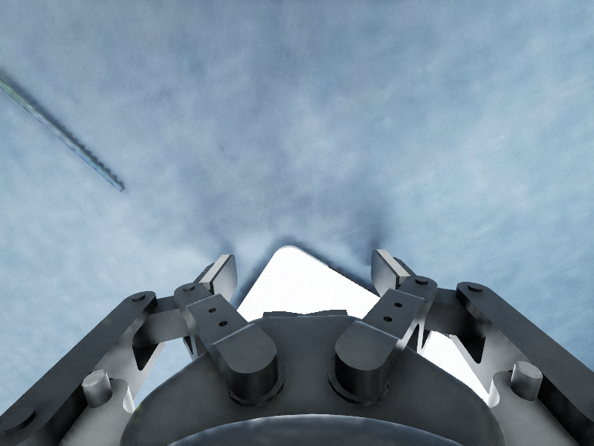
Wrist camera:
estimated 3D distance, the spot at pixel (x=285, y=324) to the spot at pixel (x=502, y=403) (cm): 6.0
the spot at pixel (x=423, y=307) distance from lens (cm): 7.9
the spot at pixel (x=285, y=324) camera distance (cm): 7.9
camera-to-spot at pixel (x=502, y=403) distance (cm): 5.7
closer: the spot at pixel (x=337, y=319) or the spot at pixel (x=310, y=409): spot at pixel (x=310, y=409)
